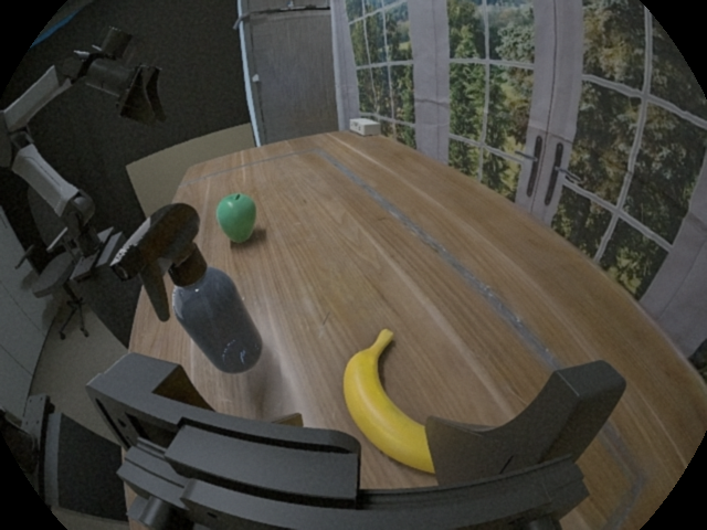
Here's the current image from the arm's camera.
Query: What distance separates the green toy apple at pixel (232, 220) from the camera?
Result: The depth of the green toy apple at pixel (232, 220) is 38.3 cm.
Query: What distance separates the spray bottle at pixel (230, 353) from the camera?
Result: The depth of the spray bottle at pixel (230, 353) is 21.5 cm.
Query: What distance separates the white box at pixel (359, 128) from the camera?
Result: The depth of the white box at pixel (359, 128) is 92.4 cm.
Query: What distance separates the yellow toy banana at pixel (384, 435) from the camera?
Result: The depth of the yellow toy banana at pixel (384, 435) is 17.4 cm.
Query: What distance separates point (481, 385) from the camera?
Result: The depth of point (481, 385) is 22.6 cm.
